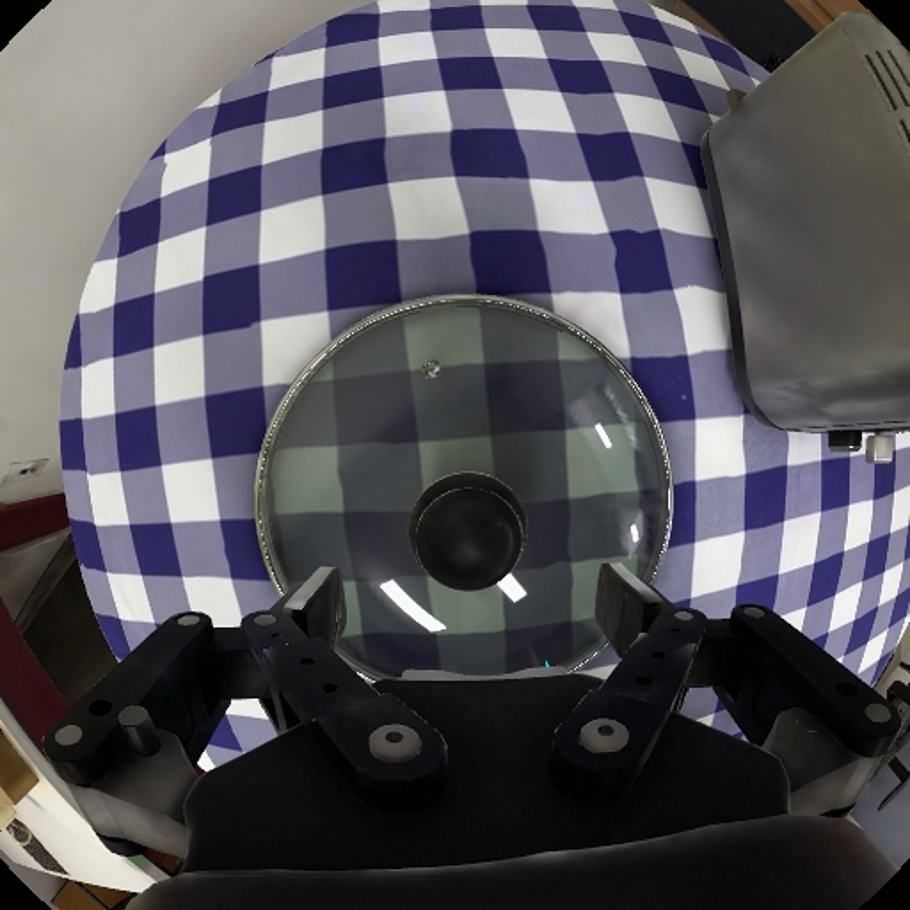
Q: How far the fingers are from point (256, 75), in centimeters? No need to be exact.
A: 39 centimeters
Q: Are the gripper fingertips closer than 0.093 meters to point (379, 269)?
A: no
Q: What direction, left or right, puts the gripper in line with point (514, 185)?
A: right
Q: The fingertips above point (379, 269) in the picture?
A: no
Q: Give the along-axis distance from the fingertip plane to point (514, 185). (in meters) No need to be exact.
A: 0.09 meters
